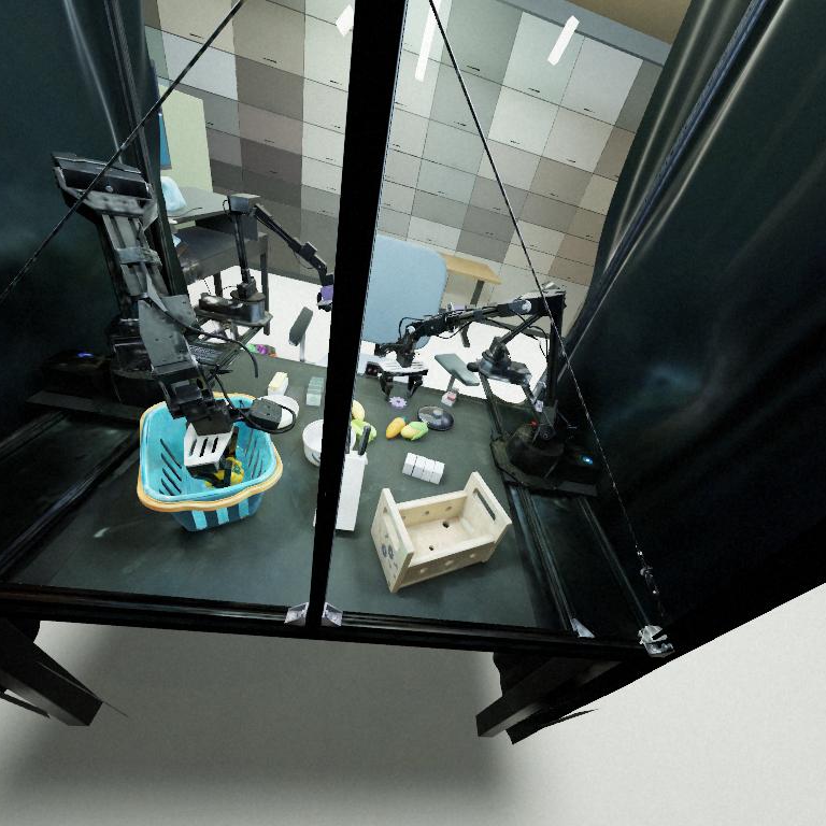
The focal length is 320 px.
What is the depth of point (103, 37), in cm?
65.6
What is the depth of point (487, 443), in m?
0.947
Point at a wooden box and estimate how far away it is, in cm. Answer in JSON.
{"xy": [466, 515], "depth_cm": 67.4}
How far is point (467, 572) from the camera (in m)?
0.611
